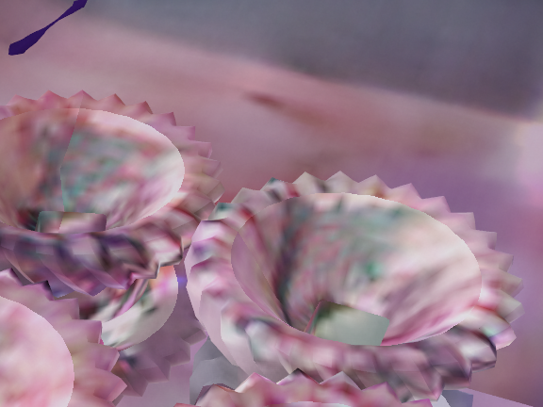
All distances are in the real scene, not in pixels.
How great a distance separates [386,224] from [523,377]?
4.10 inches

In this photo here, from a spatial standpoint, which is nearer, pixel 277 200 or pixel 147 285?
pixel 277 200

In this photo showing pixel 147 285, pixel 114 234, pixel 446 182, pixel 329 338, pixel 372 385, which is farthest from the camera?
pixel 446 182

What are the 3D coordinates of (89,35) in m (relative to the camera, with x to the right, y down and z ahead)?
(-0.071, -0.065, 0.478)

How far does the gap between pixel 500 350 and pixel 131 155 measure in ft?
0.424

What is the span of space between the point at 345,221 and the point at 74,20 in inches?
10.47

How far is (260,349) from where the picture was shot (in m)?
0.207

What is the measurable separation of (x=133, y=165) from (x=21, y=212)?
2.5 centimetres

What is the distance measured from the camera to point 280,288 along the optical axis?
236mm

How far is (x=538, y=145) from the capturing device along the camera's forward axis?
0.432m

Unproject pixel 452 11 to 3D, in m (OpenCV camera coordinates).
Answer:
(0.069, -0.073, 0.474)

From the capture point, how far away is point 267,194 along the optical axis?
0.796 feet

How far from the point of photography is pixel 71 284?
22.6 cm

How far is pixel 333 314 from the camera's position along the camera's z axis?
24.5 centimetres

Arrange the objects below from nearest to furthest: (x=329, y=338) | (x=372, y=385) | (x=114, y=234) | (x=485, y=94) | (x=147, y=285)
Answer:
(x=372, y=385) < (x=114, y=234) < (x=329, y=338) < (x=147, y=285) < (x=485, y=94)

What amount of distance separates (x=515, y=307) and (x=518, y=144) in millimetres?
218

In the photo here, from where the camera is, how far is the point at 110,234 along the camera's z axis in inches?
8.96

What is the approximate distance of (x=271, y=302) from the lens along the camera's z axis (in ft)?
0.752

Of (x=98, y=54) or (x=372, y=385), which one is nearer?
(x=372, y=385)

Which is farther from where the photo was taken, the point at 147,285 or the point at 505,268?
the point at 147,285

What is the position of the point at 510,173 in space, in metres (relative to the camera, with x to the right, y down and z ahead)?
(0.079, -0.010, 0.411)

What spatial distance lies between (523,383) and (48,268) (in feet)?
0.500

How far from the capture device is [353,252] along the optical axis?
24.5 cm
